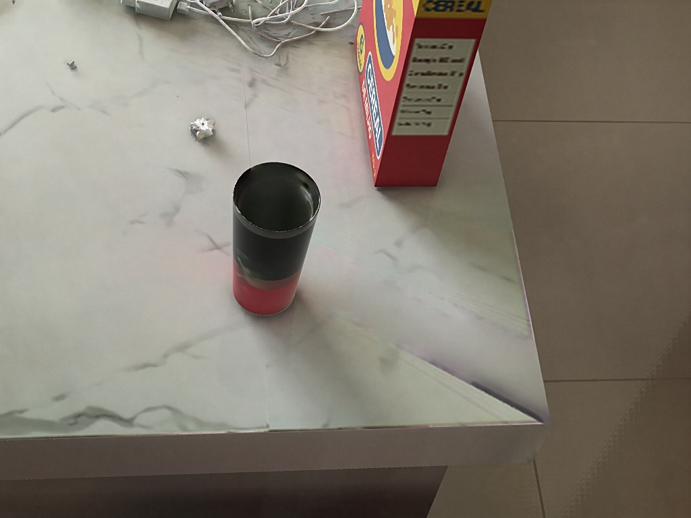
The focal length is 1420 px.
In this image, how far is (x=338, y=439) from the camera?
1429mm

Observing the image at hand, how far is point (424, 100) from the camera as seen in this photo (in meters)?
1.473

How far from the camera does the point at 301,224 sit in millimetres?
1424

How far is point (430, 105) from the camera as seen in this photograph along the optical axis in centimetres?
148.2

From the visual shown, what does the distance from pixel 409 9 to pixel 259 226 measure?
267 millimetres

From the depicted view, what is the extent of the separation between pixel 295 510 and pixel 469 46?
625mm

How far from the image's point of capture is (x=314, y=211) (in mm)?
1373

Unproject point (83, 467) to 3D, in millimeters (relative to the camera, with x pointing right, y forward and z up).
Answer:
(-264, 1427, -211)

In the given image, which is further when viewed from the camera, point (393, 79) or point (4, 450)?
point (393, 79)

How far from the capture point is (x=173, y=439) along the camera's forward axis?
1.395 metres

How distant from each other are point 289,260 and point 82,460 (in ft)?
0.948

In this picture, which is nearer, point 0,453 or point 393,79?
point 0,453

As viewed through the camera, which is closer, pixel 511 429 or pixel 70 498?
pixel 511 429

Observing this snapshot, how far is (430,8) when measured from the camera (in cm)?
136.0

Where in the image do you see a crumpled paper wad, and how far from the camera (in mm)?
[198, 133], 1592 mm

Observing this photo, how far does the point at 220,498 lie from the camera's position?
1.660 m

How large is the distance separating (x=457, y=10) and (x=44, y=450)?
23.17 inches

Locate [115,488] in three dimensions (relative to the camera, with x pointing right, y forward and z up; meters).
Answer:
(-0.262, 1.612, -0.262)

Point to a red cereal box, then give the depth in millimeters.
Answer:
(406, 108), 1481 millimeters
